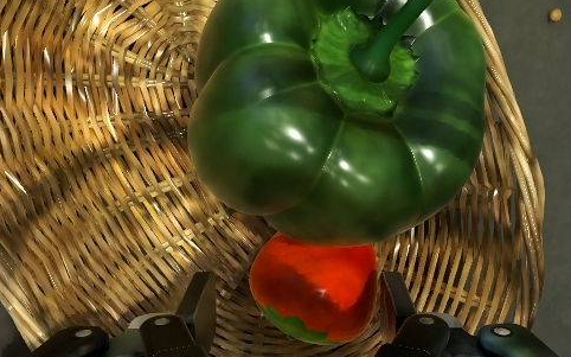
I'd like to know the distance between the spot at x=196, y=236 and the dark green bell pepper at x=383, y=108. 104 millimetres
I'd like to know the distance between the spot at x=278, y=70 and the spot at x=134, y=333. 82 millimetres
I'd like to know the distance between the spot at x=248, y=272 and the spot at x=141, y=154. 60 millimetres
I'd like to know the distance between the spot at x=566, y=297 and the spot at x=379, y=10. 178 millimetres
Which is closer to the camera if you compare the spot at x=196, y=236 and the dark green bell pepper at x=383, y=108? the dark green bell pepper at x=383, y=108
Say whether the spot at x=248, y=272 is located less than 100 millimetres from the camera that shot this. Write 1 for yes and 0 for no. 0
